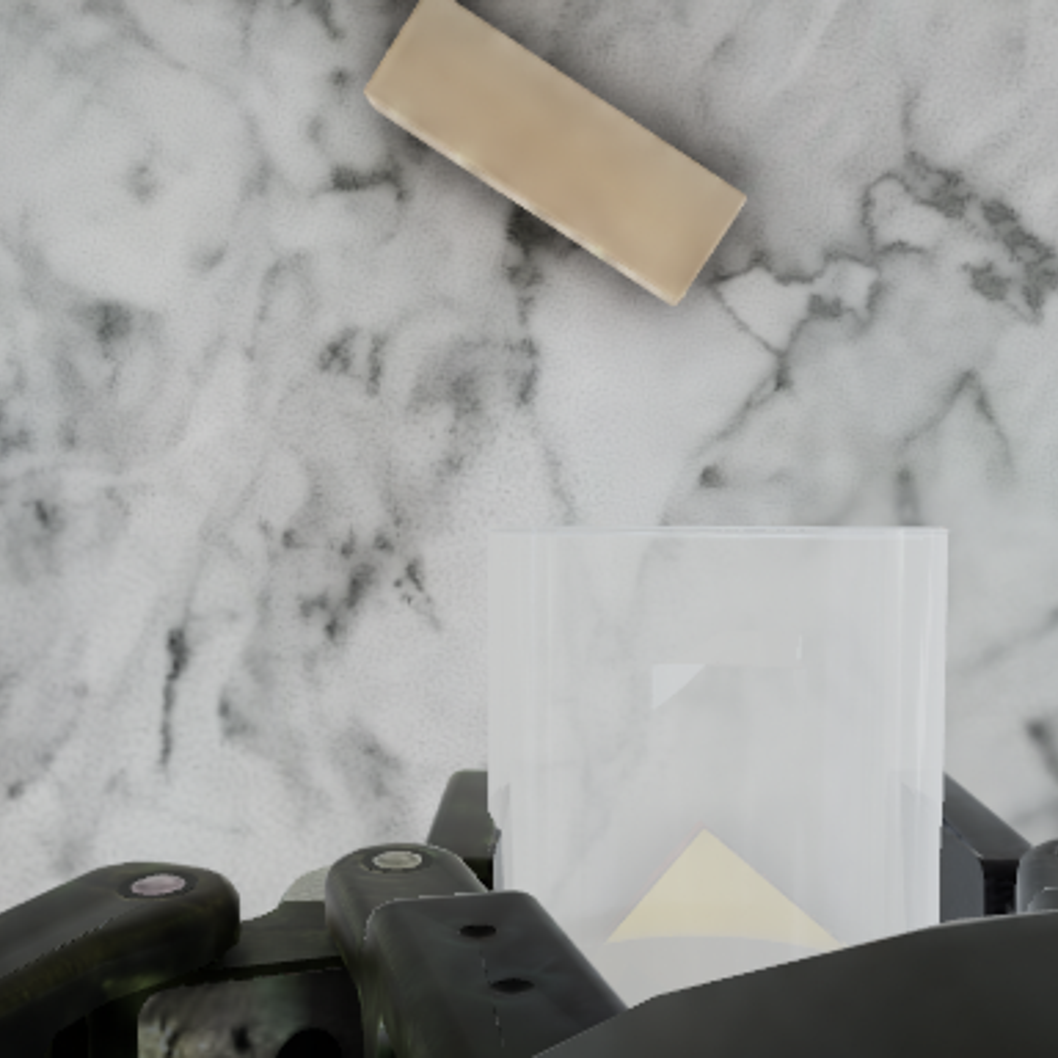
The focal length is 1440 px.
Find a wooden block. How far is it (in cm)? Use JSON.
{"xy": [494, 130], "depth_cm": 28.5}
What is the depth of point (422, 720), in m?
0.31
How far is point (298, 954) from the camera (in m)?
0.11
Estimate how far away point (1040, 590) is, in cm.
30.6
